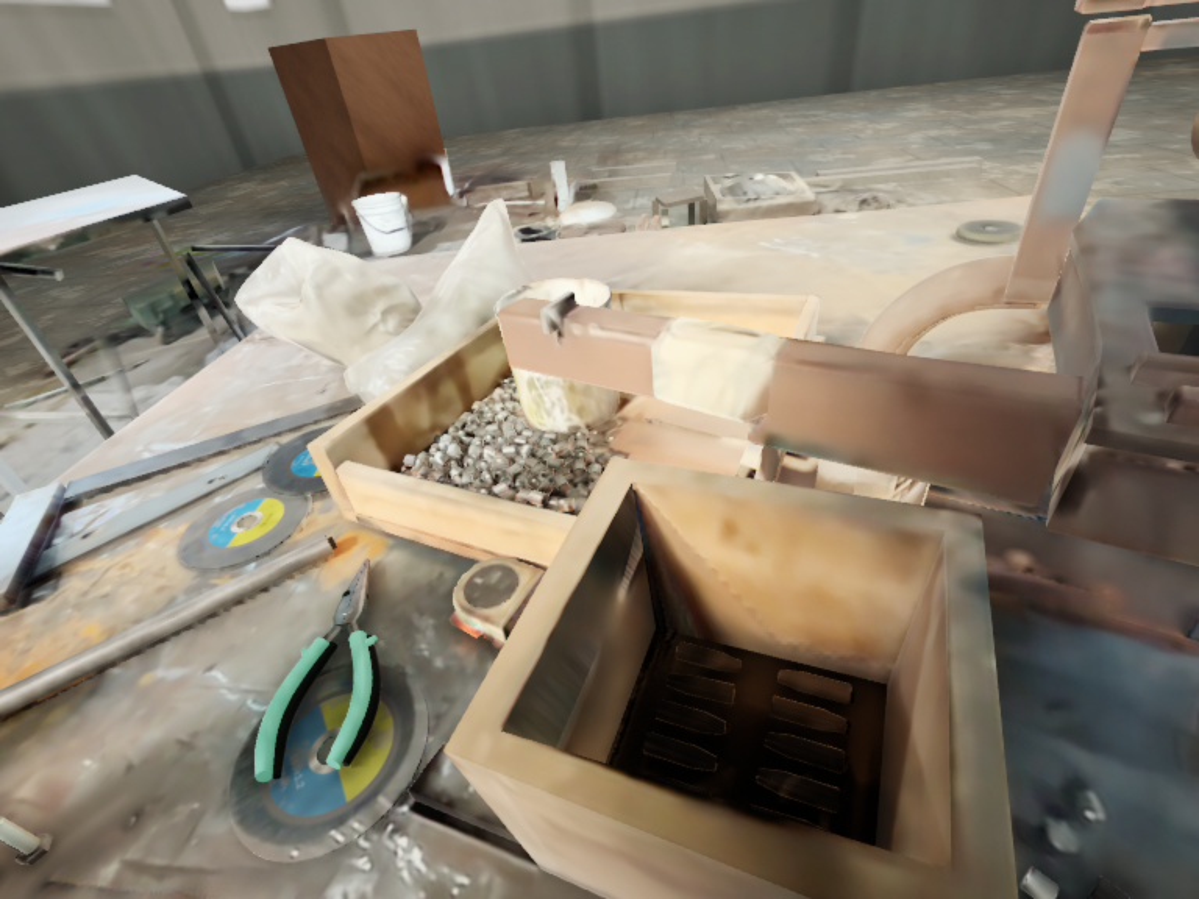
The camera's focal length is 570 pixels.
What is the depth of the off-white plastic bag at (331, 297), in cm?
62.5
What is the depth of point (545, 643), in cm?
18.8
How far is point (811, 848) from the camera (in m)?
0.134
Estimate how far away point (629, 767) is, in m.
0.265
